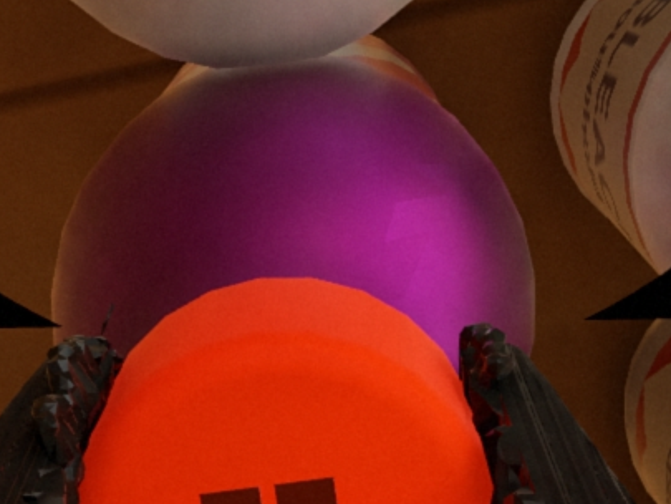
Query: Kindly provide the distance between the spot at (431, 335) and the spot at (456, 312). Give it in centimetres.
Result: ~0.7 cm
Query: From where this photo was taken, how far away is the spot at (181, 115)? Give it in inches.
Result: ~6.0 in
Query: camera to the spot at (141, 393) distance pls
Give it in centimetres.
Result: ~9.9 cm
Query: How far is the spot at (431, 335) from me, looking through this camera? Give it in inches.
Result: ~5.0 in
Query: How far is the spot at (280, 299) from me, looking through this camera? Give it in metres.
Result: ~0.106 m
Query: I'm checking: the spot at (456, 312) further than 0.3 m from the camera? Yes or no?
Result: No
